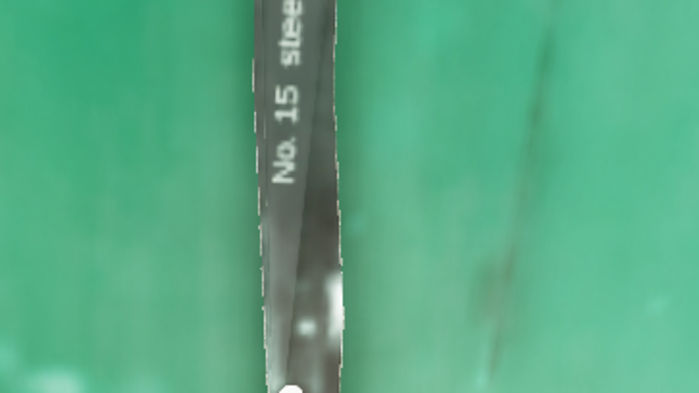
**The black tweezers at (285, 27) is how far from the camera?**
Approx. 11.3 cm.

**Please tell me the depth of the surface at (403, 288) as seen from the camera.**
Approx. 13.6 cm.

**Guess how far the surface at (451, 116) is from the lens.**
Approx. 12.4 cm.

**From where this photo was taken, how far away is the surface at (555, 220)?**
Approx. 13.3 cm.

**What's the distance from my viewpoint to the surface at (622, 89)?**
Approx. 12.4 cm.

